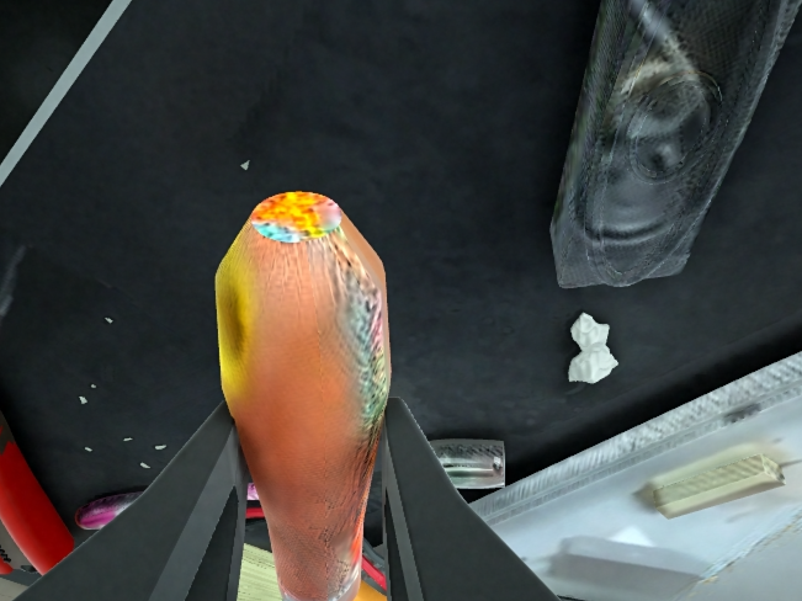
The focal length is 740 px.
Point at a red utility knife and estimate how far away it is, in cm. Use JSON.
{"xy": [32, 543], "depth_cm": 32.0}
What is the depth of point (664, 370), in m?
0.233
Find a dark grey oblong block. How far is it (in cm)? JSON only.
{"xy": [660, 99], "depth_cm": 13.3}
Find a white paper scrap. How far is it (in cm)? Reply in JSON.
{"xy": [589, 363], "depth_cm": 22.6}
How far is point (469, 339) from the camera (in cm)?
22.8
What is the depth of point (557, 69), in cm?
15.6
